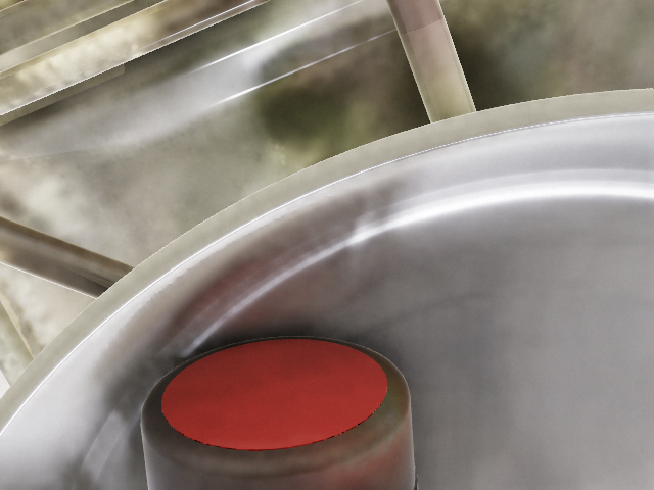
> What is the distance between the surface at x=559, y=37 and the grate at x=93, y=48, measured point to point?
A) 774 mm B) 100 mm C) 392 mm D) 198 mm
B)
> Does the surface at x=354, y=409 fall at a range of less than 220 mm from the camera?
A) No B) Yes
B)
> Could you estimate how far the grate at x=93, y=48 is from the camera?
A) 336 mm B) 74 mm C) 717 mm D) 157 mm
D)
> From the camera, how far is the surface at x=559, y=37?
A) 175 mm B) 102 mm
A)
> Depth check: is the surface at x=353, y=485 in front of the surface at x=456, y=72 from the camera's point of view?
A) Yes B) No
A)
> Estimate depth: the surface at x=87, y=176.
A) 47 mm B) 93 mm C) 23 mm D) 185 mm
D)
